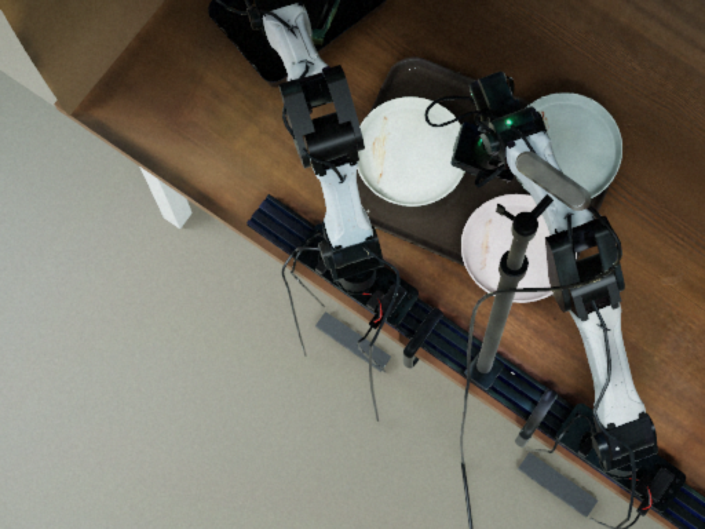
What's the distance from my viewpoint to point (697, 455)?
It's about 2.50 metres away.
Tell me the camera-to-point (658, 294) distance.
2.57 metres or so.
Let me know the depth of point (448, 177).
Maybe 2.60 metres.
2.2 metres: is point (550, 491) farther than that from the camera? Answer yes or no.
Yes.
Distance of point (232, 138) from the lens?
Point (232, 138) sits about 2.66 metres away.
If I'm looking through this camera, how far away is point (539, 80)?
2.67 metres.
